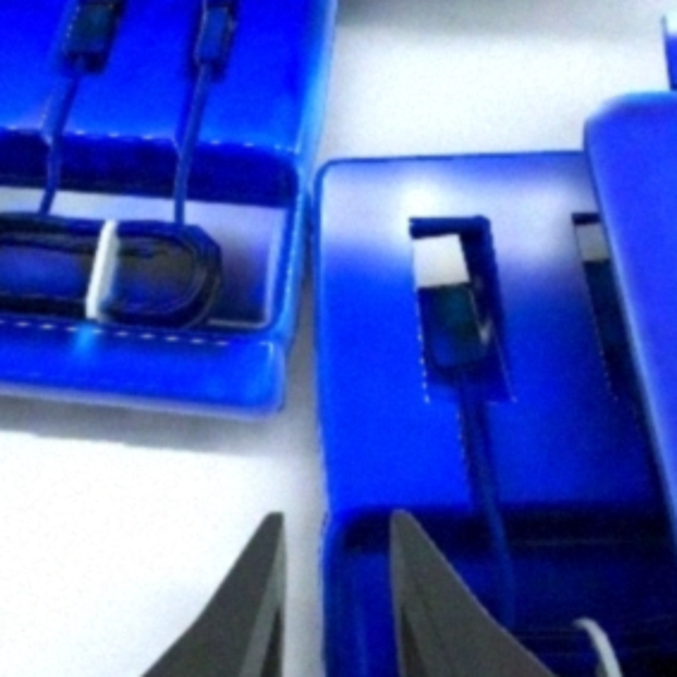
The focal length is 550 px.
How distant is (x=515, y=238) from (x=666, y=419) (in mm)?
52

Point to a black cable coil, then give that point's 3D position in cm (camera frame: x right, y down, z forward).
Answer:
(175, 273), at (-4.0, -1.6, 13.1)

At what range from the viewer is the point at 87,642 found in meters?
0.12

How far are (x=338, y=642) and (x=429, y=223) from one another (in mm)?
89

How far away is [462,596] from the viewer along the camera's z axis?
77 millimetres

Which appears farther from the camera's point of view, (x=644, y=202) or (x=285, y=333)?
(x=285, y=333)

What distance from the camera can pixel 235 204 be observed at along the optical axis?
146mm

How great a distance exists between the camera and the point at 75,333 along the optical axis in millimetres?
122

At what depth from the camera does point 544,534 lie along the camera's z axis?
125 millimetres

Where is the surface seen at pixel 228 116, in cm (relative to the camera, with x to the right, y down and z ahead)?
(-2.9, -5.9, 13.7)

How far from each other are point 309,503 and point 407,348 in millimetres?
42

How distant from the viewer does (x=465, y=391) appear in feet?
0.39

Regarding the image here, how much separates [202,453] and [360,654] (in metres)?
0.05

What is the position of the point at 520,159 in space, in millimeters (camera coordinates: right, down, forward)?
(45, -45, 133)

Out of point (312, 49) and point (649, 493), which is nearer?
point (649, 493)

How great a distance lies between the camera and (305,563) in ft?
0.41

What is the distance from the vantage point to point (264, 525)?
0.325ft

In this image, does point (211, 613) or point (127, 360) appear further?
point (127, 360)
